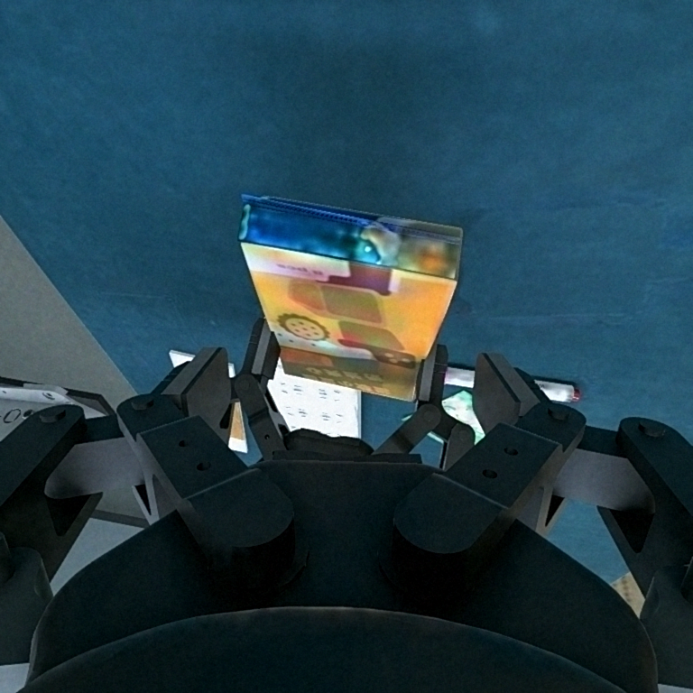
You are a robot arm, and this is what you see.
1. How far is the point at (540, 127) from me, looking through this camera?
0.229 m
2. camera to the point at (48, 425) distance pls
0.098 m
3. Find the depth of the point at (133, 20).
0.228 m
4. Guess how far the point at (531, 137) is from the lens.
0.234 m
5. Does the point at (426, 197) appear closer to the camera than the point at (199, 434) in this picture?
no
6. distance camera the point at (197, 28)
0.225 m
